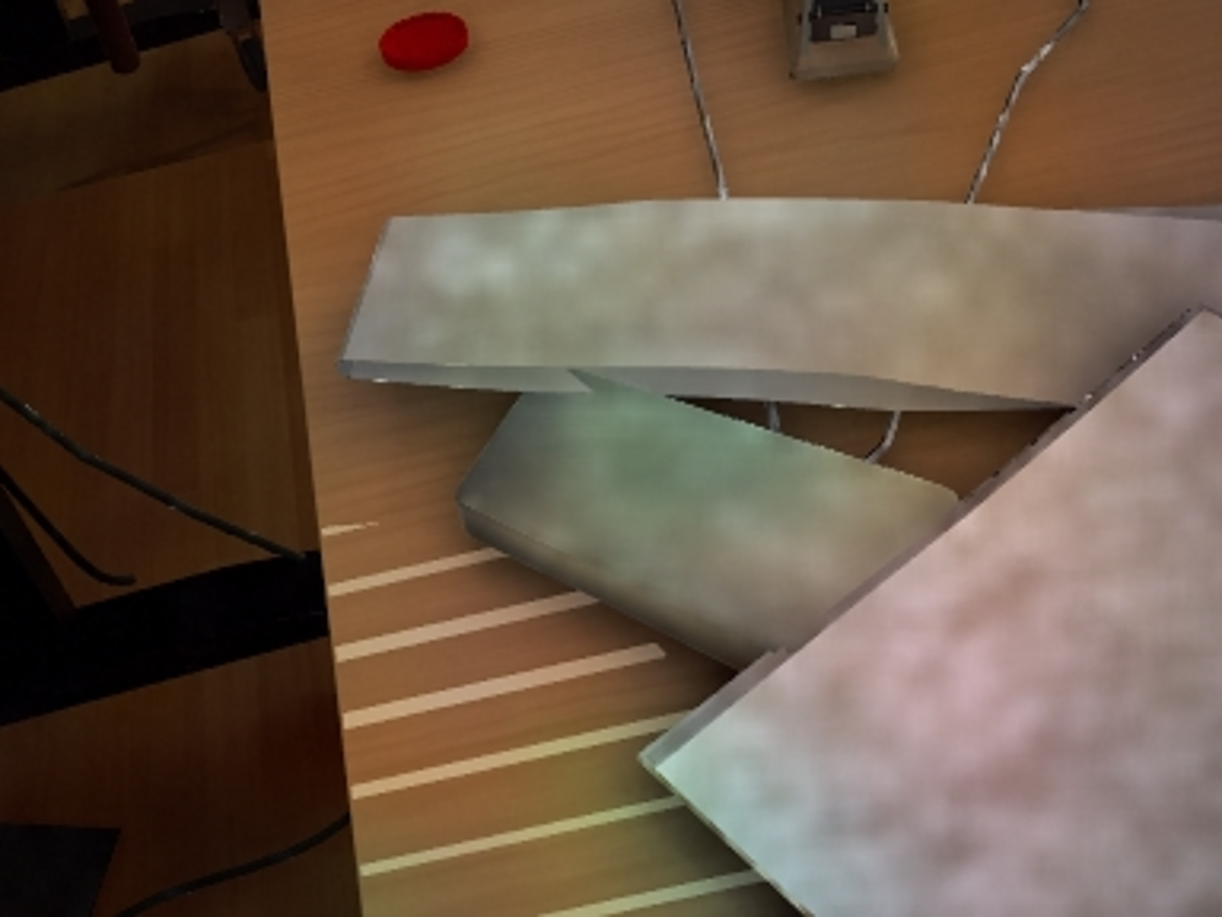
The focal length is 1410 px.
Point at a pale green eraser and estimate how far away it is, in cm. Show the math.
Position in the image: (717, 574)
Edge pixels: (477, 461), (862, 584)
Size in pixels = √((862 - 477)² + (584 - 461)²) = 404 px
Real size ≈ 9.3 cm
Distance = focal length · real size / size in pixels = 1410 · 9.3 / 404 = 32.5 cm
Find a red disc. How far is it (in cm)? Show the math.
Position in the image: (418, 33)
Edge pixels: (379, 41), (467, 41)
Size in pixels = 467 - 379 = 88 px
Real size ≈ 3.3 cm
Distance = focal length · real size / size in pixels = 1410 · 3.3 / 88 = 52.9 cm
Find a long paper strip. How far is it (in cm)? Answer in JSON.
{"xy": [720, 288], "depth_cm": 34.9}
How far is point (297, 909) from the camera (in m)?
1.115
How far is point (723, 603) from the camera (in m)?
0.296
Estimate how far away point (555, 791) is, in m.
0.291
